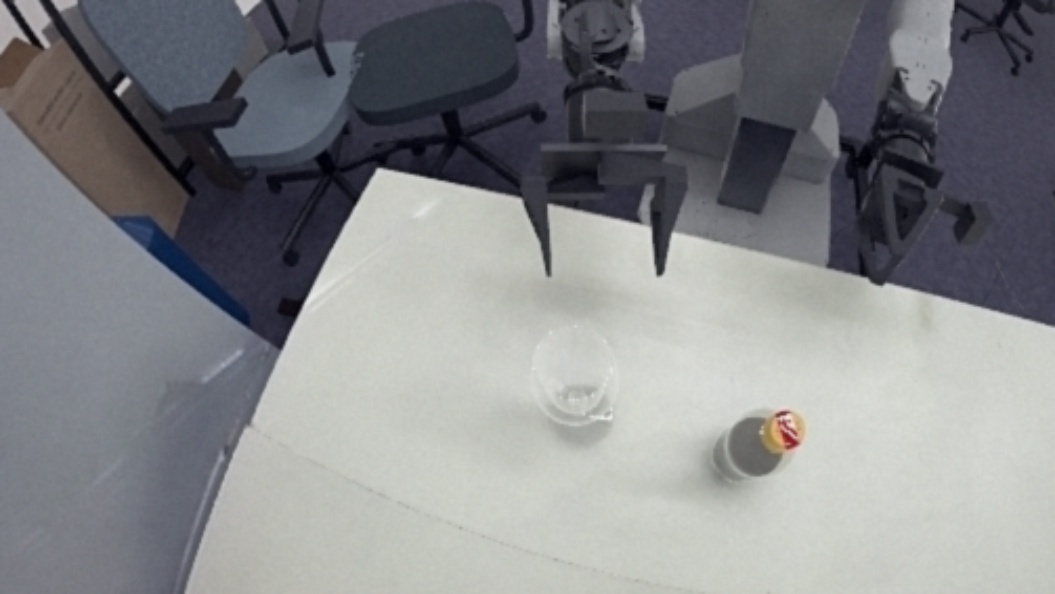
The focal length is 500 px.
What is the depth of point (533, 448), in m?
0.47
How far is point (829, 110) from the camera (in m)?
1.21
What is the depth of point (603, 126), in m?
0.33
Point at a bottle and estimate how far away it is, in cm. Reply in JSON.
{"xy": [743, 439], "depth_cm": 35.8}
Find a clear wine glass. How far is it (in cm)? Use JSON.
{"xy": [569, 389], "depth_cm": 41.8}
